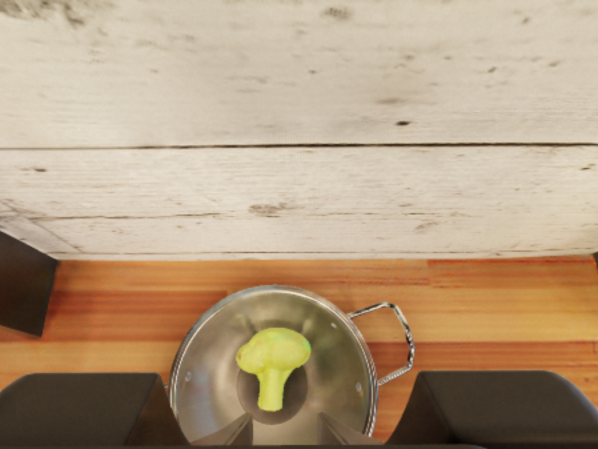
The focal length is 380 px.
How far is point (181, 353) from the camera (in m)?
0.180
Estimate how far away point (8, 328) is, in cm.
18.8
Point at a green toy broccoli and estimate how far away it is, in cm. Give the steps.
Position in the image: (284, 348)
Edges: (239, 349), (288, 375)
Span in pixels = √((288 − 239)² + (375 − 349)²) = 55 px
True span ≈ 2.8 cm
Distance from the camera = focal length × true span ÷ span in pixels = 380 × 2.8 ÷ 55 = 19.3 cm
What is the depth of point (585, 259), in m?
0.225
